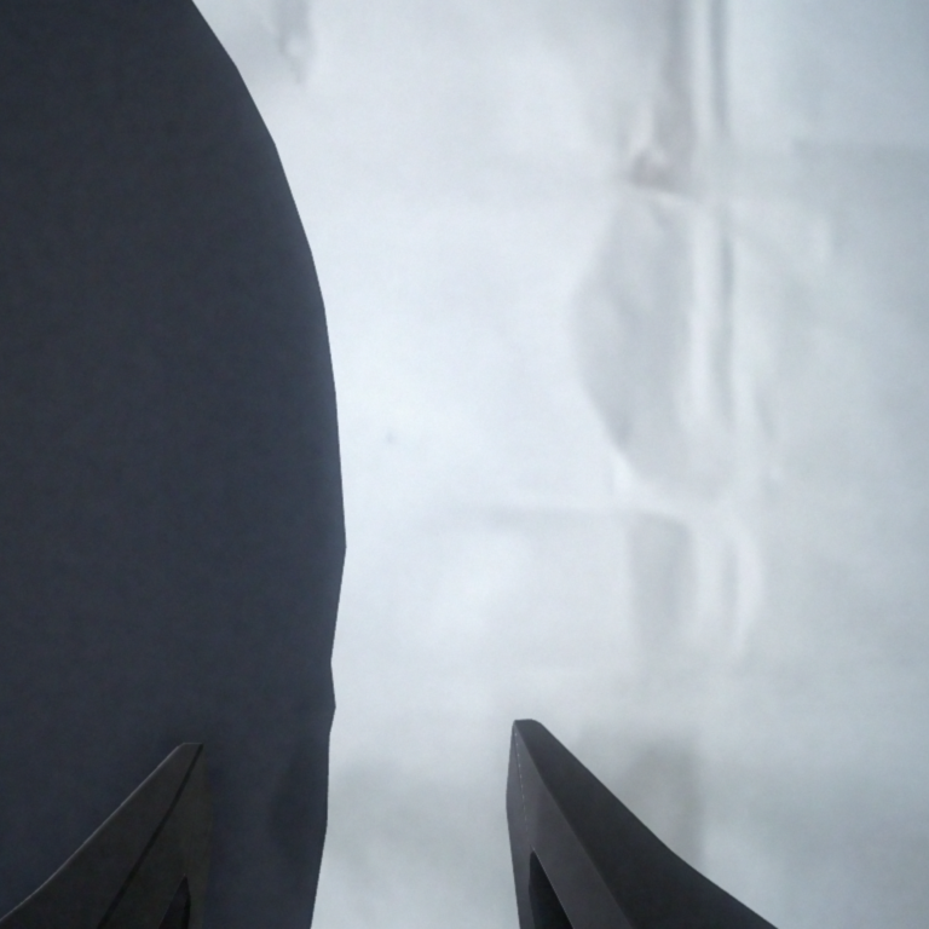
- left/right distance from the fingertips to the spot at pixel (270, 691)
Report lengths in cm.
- Approximately 1.2 cm to the left.
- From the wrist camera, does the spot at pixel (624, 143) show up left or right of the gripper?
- Hmm, right.
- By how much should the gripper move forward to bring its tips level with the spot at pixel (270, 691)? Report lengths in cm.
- That'd be 1.5 cm.
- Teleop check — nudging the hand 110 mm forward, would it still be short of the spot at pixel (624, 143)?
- Nope
